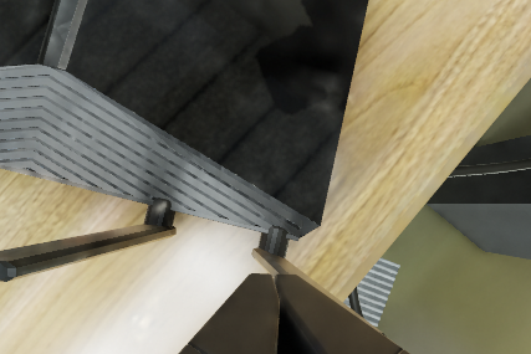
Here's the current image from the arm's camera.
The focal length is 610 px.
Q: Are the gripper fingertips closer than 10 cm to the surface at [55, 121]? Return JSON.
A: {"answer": false}
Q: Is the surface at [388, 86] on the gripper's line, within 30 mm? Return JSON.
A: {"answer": false}
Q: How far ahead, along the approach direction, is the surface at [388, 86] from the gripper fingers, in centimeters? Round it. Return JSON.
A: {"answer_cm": 20}
